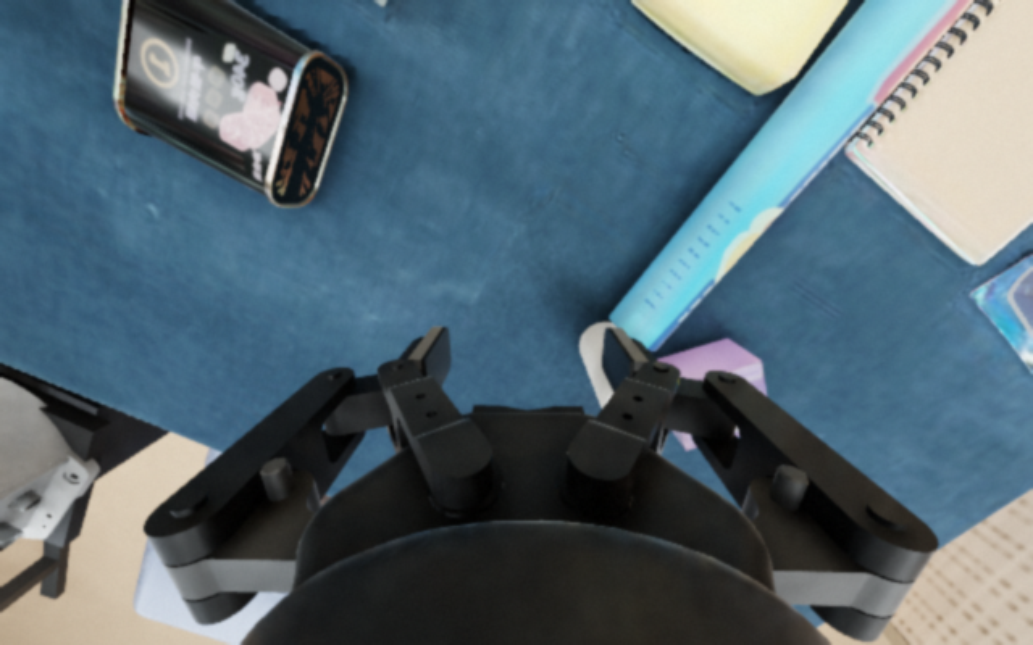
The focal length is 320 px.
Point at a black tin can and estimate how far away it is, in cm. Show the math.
Position in the image: (213, 73)
Endpoints: (188, 155), (260, 19)
Size in pixels = √((260 - 188)² + (155 - 19)²) = 154 px
True size ≈ 9.1 cm
Depth = focal length · true size / size in pixels = 320 · 9.1 / 154 = 18.9 cm
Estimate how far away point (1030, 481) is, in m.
0.33
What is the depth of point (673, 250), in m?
0.23
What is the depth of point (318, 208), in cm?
25.3
